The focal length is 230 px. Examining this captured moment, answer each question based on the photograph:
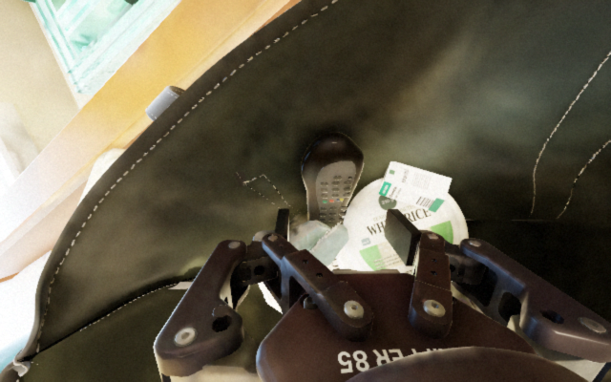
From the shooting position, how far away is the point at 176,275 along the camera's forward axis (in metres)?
0.231

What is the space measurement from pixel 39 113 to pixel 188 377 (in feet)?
5.815

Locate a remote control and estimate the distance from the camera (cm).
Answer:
(322, 173), 23.0 cm

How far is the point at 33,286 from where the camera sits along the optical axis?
2.062 ft

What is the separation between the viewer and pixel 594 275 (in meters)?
0.238

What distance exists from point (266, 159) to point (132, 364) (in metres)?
0.184

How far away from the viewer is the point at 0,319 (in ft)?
2.320

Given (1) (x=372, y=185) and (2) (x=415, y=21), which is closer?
(2) (x=415, y=21)

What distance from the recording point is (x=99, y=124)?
0.948 ft

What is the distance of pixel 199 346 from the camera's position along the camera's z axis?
0.065 m

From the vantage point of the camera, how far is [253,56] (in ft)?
0.384

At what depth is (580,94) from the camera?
118 millimetres

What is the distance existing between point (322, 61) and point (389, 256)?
221 millimetres

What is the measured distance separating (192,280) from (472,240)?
0.256m

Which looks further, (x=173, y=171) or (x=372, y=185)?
(x=372, y=185)

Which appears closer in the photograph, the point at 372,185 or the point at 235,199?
the point at 235,199

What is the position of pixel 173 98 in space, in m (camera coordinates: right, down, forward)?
(-0.096, -0.067, 0.170)

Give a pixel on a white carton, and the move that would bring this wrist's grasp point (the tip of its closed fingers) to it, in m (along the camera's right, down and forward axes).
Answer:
(400, 188), offset (0.083, -0.022, 0.087)

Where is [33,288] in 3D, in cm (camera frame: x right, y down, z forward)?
(-73.1, 26.3, 63.1)
